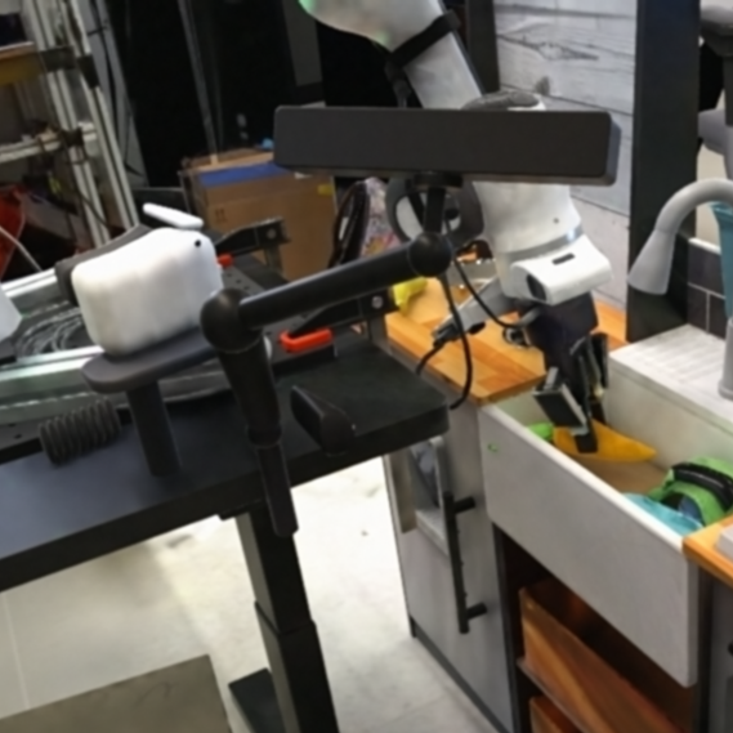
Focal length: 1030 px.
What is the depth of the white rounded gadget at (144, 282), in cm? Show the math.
Real size: about 10.0 cm
Edges: (85, 322), (209, 239)
Size in the image = sqrt((209 - 85)^2 + (322 - 239)^2) = 149 px
Distance = focal length * real size / size in the image = 1030 * 10.0 / 149 = 69.1 cm
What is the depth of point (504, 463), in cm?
109.2
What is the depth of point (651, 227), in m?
1.098
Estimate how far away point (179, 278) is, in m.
0.682
